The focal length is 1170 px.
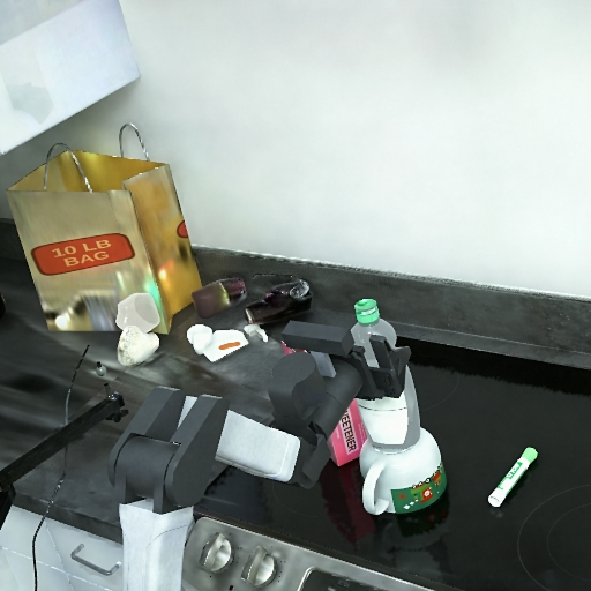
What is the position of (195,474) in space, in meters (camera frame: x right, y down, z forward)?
(-0.105, 0.188, 1.223)

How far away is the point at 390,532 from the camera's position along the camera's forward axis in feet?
5.393

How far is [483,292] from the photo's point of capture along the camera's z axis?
1.984m

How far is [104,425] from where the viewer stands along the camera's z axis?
2.055m

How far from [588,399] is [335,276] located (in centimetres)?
56.0

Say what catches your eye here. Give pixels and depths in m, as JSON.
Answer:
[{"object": "paper bag", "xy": [112, 203], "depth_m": 2.183}, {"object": "stove knob", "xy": [255, 567], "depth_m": 1.636}, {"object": "white packet", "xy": [222, 344], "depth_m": 2.179}, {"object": "white green cup", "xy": [421, 469], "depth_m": 1.648}, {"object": "dark purple container", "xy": [234, 294], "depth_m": 2.299}]

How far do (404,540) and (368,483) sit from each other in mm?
93

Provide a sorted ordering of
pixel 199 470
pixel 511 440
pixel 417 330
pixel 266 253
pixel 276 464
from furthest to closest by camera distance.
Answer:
pixel 266 253
pixel 417 330
pixel 511 440
pixel 276 464
pixel 199 470

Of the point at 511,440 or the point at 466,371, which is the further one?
the point at 466,371

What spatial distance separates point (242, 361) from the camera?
7.018ft

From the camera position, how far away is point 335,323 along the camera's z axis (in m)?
2.185

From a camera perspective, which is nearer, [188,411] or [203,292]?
[188,411]

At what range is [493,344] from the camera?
2.010 meters

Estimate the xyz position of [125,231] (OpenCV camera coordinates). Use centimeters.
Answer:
(-32.2, -12.1, 220.5)

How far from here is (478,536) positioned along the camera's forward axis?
62.96 inches

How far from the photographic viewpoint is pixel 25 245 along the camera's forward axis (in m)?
2.321

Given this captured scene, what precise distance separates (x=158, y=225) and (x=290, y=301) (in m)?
0.311

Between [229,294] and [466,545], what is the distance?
0.862 m
